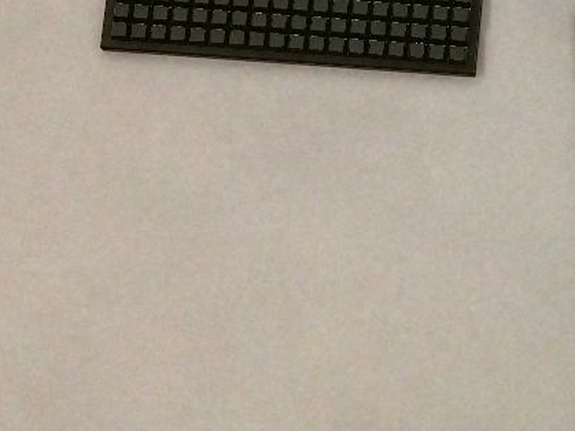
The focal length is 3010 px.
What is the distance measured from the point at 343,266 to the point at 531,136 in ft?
0.704

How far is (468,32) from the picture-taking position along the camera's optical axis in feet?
9.289

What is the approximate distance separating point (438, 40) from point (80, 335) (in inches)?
17.16

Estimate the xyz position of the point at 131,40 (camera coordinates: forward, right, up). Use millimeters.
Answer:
(2868, -149, 167)

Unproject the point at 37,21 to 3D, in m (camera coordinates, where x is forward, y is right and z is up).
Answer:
(2.897, -0.241, 0.187)

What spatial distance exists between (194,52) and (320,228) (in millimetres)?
209

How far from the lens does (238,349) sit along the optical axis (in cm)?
279.9

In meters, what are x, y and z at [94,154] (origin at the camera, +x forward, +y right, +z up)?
(2.859, -0.184, 0.058)

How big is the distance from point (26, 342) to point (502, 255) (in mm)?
453

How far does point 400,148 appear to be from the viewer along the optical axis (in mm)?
2827

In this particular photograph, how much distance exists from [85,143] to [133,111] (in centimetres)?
5.5

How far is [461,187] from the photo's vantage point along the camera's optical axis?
2.812m

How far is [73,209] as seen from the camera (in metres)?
2.849

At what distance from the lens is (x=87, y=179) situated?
285.4 centimetres

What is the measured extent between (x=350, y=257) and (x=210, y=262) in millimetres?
132

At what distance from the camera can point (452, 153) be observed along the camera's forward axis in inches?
111.04

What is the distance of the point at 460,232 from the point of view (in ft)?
9.192

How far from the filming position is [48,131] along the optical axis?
2.869 meters
